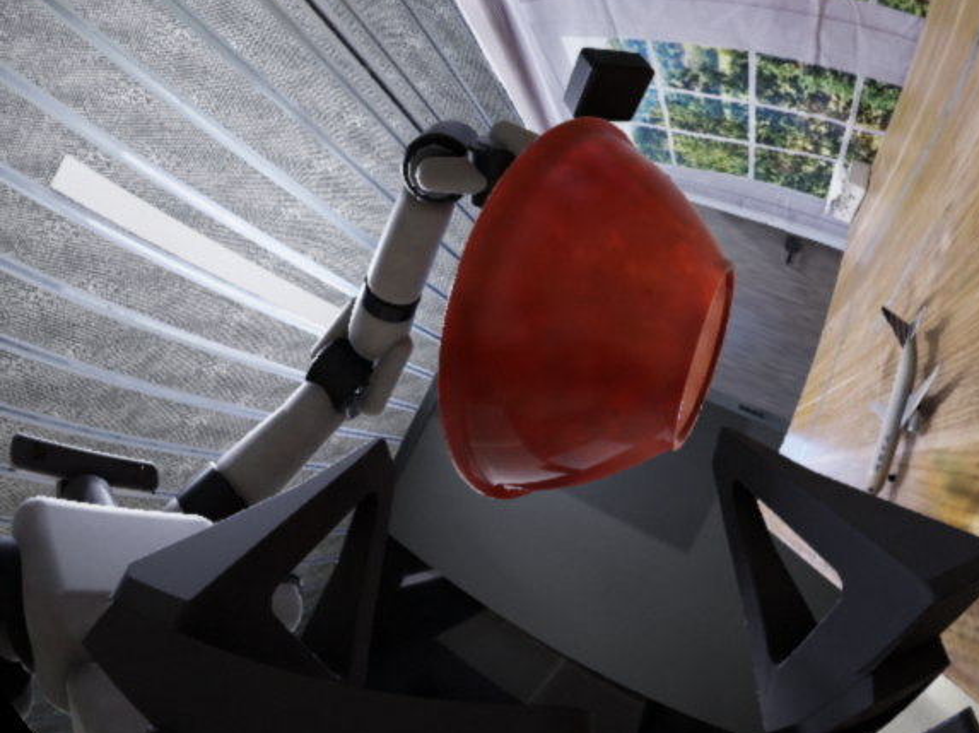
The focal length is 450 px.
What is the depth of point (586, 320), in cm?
12.1
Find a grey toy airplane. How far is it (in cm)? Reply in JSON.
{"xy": [894, 414], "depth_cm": 25.0}
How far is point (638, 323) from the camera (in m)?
0.124
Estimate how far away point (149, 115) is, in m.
0.770
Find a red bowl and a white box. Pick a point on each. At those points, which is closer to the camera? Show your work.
Red bowl: pixel (533, 306), depth: about 11.9 cm
White box: pixel (860, 173), depth: about 70.9 cm
Comparison: 11.9 < 70.9
Answer: red bowl
